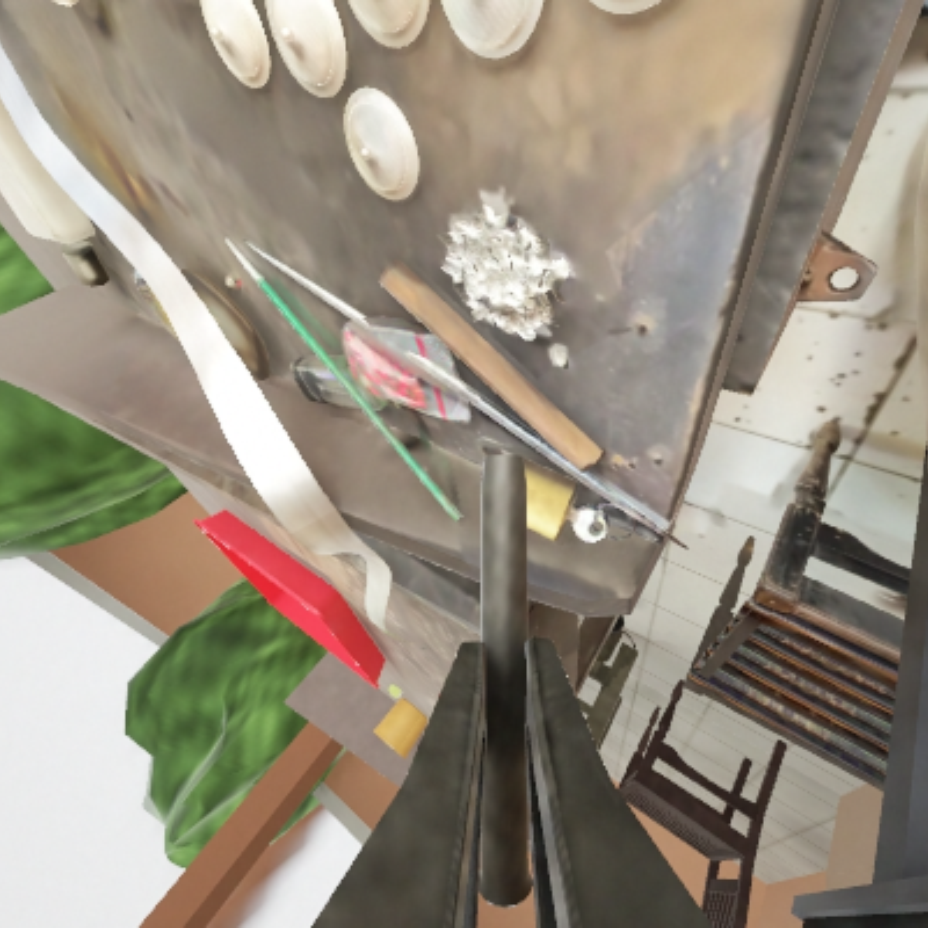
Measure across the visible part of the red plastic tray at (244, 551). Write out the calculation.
Physical size ≈ 31.9 cm
Edge pixels: (206, 519), (384, 661)
Size in the image = √((384 - 206)² + (661 - 519)²) = 228 px
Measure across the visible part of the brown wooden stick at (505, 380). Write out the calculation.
Physical size ≈ 9.8 cm
Edge pixels: (385, 267), (593, 463)
Size in the image = √((593 - 385)² + (463 - 267)²) = 286 px
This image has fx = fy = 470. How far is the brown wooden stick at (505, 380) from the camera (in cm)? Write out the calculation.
Depth = focal length × physical size / size in the image = 470 × 9.8 / 286 = 16.1 cm
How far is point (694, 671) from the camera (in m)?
1.01
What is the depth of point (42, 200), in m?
0.28
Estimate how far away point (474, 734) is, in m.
0.07
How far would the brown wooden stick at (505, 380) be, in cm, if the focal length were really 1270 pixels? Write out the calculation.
Depth = focal length × physical size / size in the image = 1270 × 9.8 / 286 = 43.5 cm
